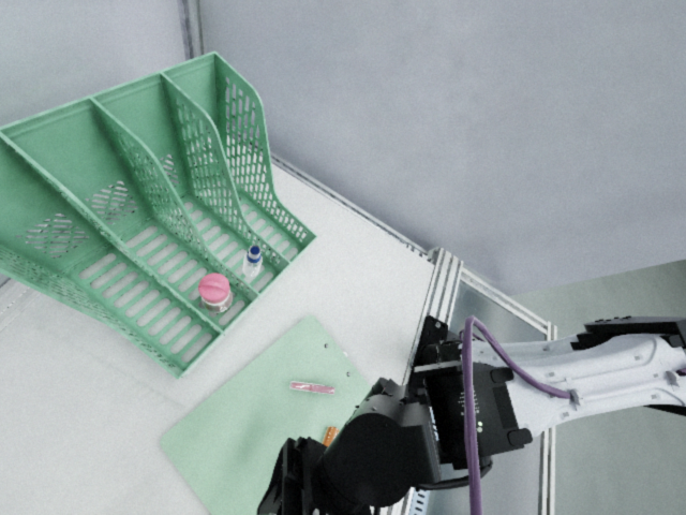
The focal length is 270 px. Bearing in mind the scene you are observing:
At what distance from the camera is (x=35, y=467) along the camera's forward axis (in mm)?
379

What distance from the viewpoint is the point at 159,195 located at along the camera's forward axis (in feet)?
1.305

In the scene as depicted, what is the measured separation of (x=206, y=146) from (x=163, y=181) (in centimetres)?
8.3

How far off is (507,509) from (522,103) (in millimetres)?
858

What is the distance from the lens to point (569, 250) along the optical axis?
23.85 inches

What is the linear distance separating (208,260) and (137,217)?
0.138 meters

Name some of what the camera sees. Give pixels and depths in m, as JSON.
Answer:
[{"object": "green file rack", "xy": [35, 155], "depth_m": 0.288}]

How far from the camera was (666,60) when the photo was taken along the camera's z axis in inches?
12.37

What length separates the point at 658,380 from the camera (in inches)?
9.23

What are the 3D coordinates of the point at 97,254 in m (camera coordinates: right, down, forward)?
(-0.422, -0.004, 0.477)

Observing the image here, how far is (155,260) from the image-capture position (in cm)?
50.9

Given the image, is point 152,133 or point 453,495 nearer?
point 152,133

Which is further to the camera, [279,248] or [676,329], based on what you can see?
[279,248]

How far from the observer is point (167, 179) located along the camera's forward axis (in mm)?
324

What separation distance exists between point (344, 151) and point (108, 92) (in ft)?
1.418

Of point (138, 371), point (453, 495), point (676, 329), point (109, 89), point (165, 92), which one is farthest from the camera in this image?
point (453, 495)

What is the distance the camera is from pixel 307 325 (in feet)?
1.806

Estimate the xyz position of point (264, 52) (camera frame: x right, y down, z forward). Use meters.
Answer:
(-0.149, -0.392, 0.517)
